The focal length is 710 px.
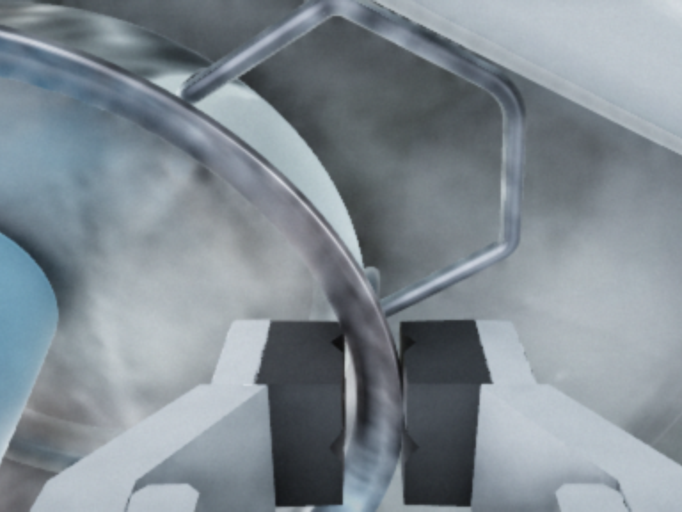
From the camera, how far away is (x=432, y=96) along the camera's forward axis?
0.116 m

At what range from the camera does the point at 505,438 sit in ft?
0.246

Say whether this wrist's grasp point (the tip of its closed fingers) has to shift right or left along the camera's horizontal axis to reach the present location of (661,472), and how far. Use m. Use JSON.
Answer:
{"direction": "right", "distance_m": 0.024}

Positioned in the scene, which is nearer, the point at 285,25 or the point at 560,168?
the point at 285,25

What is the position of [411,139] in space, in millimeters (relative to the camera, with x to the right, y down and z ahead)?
(12, -20, 120)

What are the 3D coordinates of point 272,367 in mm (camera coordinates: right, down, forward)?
(-8, 13, 81)

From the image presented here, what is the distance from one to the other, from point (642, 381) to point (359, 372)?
0.091m

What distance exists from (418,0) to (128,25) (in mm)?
55

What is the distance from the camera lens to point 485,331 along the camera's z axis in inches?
3.46

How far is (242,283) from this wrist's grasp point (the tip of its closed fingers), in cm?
2.7

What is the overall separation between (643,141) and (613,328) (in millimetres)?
40

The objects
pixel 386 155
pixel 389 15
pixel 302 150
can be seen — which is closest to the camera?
pixel 389 15

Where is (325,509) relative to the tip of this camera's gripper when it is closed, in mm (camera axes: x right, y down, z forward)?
(-6, 22, 2)

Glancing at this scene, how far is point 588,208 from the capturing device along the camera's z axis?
0.128 metres

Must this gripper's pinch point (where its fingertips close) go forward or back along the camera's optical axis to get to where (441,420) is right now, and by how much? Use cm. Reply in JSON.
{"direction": "back", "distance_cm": 1.9}

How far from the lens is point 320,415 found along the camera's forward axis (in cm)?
8.0

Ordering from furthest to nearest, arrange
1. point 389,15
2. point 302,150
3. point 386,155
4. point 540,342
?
point 540,342, point 386,155, point 302,150, point 389,15

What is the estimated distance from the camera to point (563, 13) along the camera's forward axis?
0.043m

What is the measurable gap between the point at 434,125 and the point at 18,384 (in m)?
0.075

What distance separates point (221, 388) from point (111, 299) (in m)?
0.048

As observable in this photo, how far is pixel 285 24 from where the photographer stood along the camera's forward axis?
68 millimetres

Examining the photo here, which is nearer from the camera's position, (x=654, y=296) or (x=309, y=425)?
(x=309, y=425)

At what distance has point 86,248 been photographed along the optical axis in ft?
0.369

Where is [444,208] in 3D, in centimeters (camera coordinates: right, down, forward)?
(1.9, -0.8, 12.7)

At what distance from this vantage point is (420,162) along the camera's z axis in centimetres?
12.2

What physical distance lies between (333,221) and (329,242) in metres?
0.019
